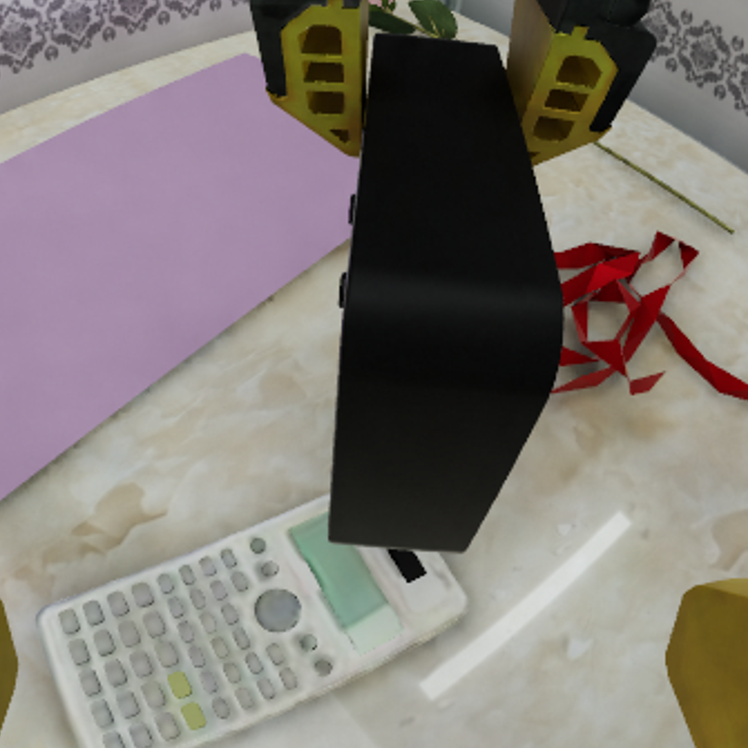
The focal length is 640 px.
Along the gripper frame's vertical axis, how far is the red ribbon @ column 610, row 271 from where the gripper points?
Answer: 1.8 centimeters up
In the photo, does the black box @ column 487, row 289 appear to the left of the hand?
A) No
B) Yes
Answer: A
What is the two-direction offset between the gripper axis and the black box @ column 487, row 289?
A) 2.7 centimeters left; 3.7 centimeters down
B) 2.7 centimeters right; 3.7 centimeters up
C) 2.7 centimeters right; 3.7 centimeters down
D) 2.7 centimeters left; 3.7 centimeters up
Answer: B
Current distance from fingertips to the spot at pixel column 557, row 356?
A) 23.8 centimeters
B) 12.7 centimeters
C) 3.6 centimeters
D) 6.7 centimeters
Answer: D
